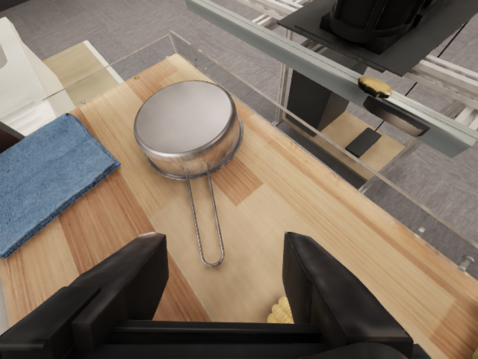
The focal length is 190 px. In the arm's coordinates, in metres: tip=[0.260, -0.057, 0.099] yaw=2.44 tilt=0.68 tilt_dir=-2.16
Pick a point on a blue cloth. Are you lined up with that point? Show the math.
Blue cloth: pixel (57, 176)
Going straight down, the gripper lands at: (237, 261)
Offset right in the picture ≈ -0.166 m
Offset up in the picture ≈ 0.074 m
Picture right, in the arm's axes = (cos(yaw), sin(yaw)) = (cos(2.44), sin(2.44)) = (-0.764, 0.645)
Picture up, in the arm's axes = (-sin(yaw), cos(yaw)) = (-0.645, -0.764)
Move = offset right × picture right + offset up × picture up = -0.166 × (-0.764, 0.645) + 0.074 × (-0.645, -0.764) = (0.079, -0.164) m
New position = tip + move = (0.260, -0.057) + (0.079, -0.164) = (0.339, -0.221) m
Length of the move = √(0.079² + (-0.164)²) = 0.182 m
Lined up (within 0.02 m)? 0.182 ≥ 0.02, so no
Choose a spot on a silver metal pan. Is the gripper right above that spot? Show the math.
Silver metal pan: pixel (192, 138)
Going straight down, the gripper lands at: (237, 261)
Offset right in the picture ≈ -0.033 m
Offset up in the picture ≈ 0.089 m
Picture right, in the arm's axes = (cos(yaw), sin(yaw)) = (cos(2.44), sin(2.44)) = (-0.764, 0.645)
Picture up, in the arm's axes = (-sin(yaw), cos(yaw)) = (-0.645, -0.764)
Move = offset right × picture right + offset up × picture up = -0.033 × (-0.764, 0.645) + 0.089 × (-0.645, -0.764) = (-0.032, -0.089) m
New position = tip + move = (0.260, -0.057) + (-0.032, -0.089) = (0.228, -0.146) m
Length of the move = √((-0.032)² + (-0.089)²) = 0.095 m
Lined up (within 0.02 m)? 0.095 ≥ 0.02, so no
